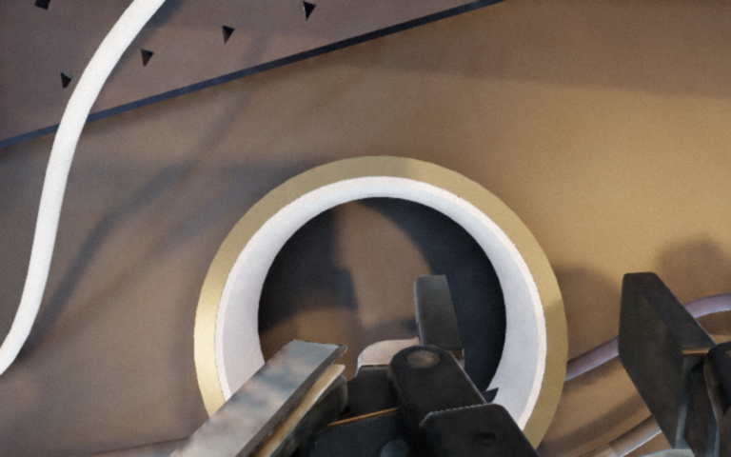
Operator: If you measured straight from the surface at (48,126) to the surface at (433,121) with a ruler, what would you get? (in mm) Tell me briefly.
Robot: Estimated: 116 mm.
Operator: How far off is the surface at (468,73) from whoever took this picture? (in mm) Tell me briefly.
Robot: That's 224 mm.
Operator: What's the 3D distance the surface at (468,73) to the surface at (49,8)? (in mm) Tell me briefly.
Robot: They're about 129 mm apart.
Operator: Quick sanity check: the surface at (235,100) more than 600 mm out from the camera? Return a boolean.
Robot: false
Operator: Any idea how far the surface at (235,100) is from the surface at (87,159)? (in mm) Tell me briefly.
Robot: Straight line: 50 mm.
Operator: Distance of the surface at (143,447) from the lens? (in mm) Tell me briefly.
Robot: The surface at (143,447) sits about 212 mm away.
Operator: Say the depth of the surface at (49,8). (in mm) Tell me briefly.
Robot: The surface at (49,8) sits about 220 mm away.
Operator: i need the depth for the surface at (433,121)
(in mm) Tell me briefly.
Robot: Roughly 224 mm.
